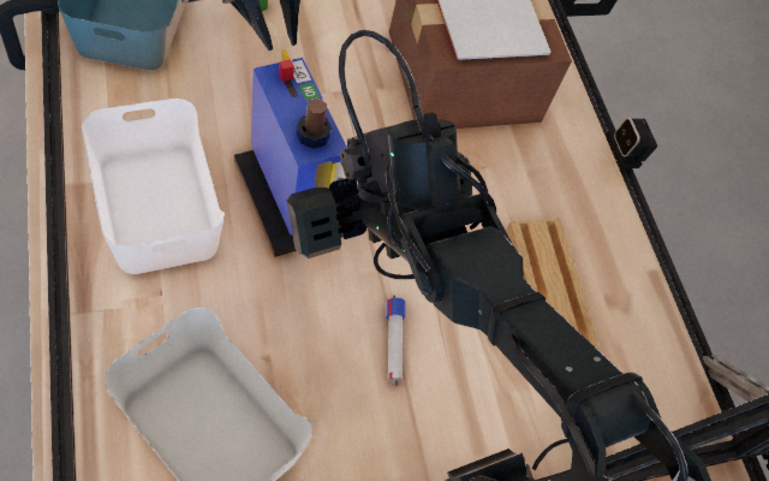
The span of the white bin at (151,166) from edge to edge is 13 cm.
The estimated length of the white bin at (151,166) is 20 cm.
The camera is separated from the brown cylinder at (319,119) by 86 cm.
